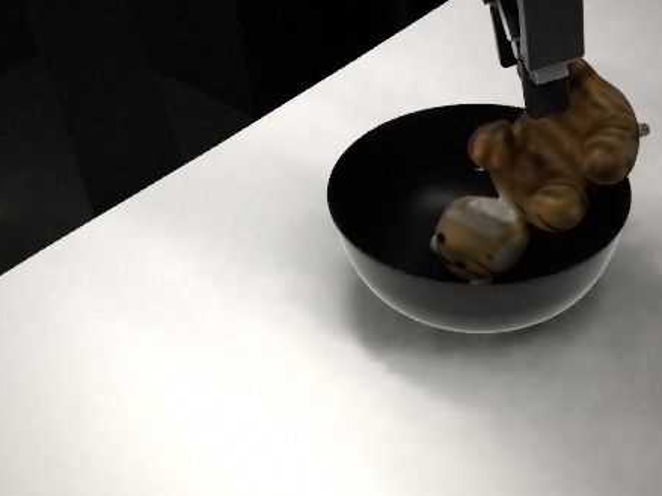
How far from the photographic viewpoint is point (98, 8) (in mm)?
1107

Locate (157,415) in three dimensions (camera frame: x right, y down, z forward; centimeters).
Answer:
(-9.5, 9.2, 52.2)

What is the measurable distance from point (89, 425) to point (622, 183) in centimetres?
32.6

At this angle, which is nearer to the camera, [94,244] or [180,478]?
[180,478]

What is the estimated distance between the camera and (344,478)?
48.1 centimetres

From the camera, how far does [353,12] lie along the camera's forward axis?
1275 mm

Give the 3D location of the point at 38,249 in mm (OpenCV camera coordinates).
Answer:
(-563, 3, 1834)

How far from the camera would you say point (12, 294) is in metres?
0.608

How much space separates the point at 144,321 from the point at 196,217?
0.332 ft

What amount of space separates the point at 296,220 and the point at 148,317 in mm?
122

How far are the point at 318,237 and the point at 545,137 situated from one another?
0.166 m

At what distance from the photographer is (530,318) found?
51.3 cm

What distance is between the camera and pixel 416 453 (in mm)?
489

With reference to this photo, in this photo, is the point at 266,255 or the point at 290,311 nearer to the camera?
the point at 290,311

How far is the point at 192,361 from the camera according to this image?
551mm

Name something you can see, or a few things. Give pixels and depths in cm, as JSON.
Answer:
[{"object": "brown striped toy tiger", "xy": [530, 163], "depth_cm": 53.6}]

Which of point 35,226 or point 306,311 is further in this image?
point 35,226

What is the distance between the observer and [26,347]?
57.0cm
